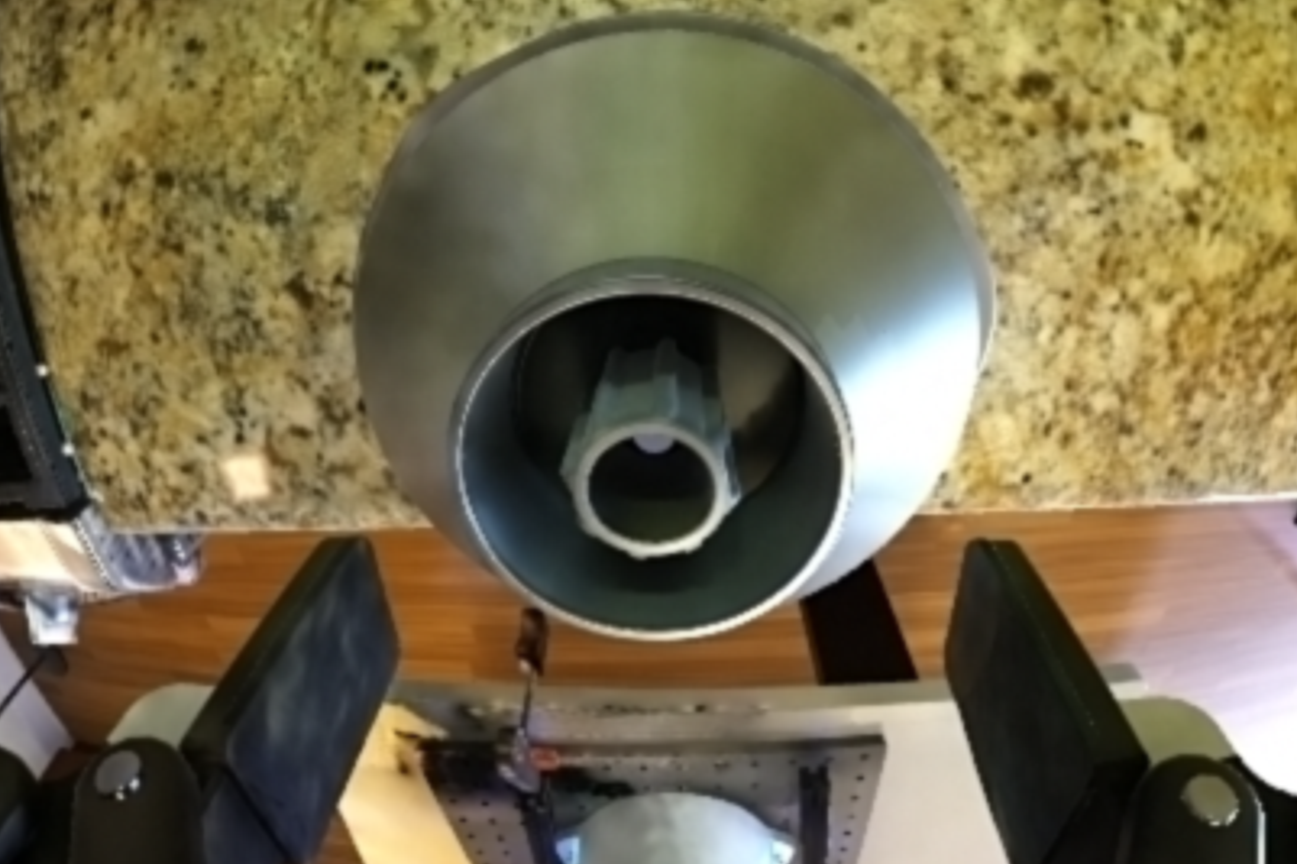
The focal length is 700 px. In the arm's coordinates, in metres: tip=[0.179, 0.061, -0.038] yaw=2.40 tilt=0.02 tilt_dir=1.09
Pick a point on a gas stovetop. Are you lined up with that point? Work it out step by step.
Gas stovetop: pixel (30, 412)
Where the gripper would land: (673, 460)
Gap right in the picture ≈ -0.341 m
Gap up in the picture ≈ -0.030 m (measured parallel to the ground, though from here the point appears above the landing spot)
Picture right, in the arm's axes = (cos(yaw), sin(yaw)) = (cos(2.40), sin(2.40)) = (-0.737, 0.675)
Picture up, in the arm's axes = (-sin(yaw), cos(yaw)) = (-0.675, -0.737)
Move = gap right × picture right + gap up × picture up = -0.341 × (-0.737, 0.675) + (-0.030) × (-0.675, -0.737) = (0.272, -0.208) m
Target = tip + move = (0.179, 0.061) + (0.272, -0.208) = (0.451, -0.147) m
Distance to move = √(0.272² + (-0.208)²) = 0.342 m
Lined up (within 0.02 m)? 0.342 ≥ 0.02, so no
